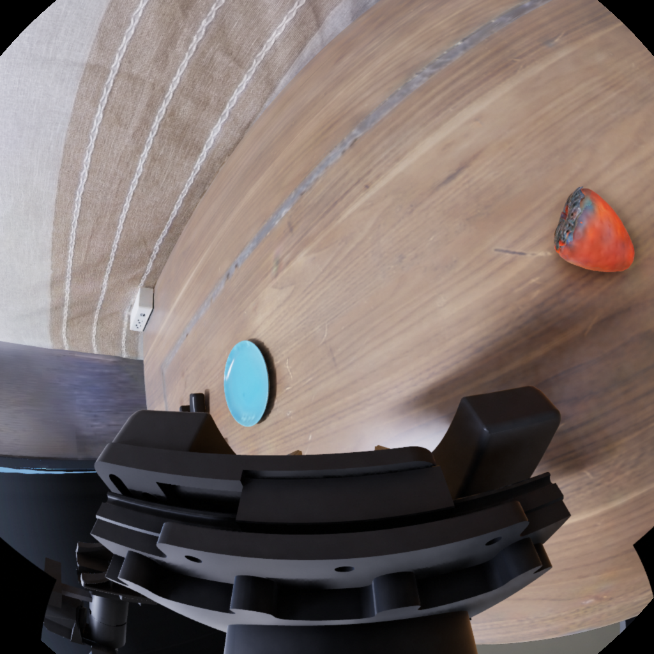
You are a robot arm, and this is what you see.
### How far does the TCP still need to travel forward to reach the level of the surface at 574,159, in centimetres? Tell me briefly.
4.2 cm.

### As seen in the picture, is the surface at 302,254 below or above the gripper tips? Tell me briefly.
In the picture, the surface at 302,254 is above the gripper tips.

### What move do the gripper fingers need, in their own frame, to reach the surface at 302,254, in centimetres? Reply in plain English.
Roughly 2.8 cm to the left, 7.4 cm up and 18.3 cm forward.

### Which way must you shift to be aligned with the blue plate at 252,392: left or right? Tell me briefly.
Left, no doubt.

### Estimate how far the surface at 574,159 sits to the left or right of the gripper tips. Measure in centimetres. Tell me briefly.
Around 15.4 cm to the right.

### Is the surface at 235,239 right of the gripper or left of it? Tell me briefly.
Going by the photo, left.

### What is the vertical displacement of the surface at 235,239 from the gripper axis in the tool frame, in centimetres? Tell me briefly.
Estimate: 7.7 cm up.

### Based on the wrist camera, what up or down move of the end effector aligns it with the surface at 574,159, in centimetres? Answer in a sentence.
Offset is 17.7 cm up.

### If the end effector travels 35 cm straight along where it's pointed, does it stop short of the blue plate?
No.

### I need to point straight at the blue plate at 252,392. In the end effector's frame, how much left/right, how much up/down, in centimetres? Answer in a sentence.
Aligning the claw with the blue plate at 252,392 in the gripper's own frame takes 8.8 cm to the left and 7.3 cm down.

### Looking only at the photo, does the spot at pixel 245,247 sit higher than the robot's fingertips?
Yes.

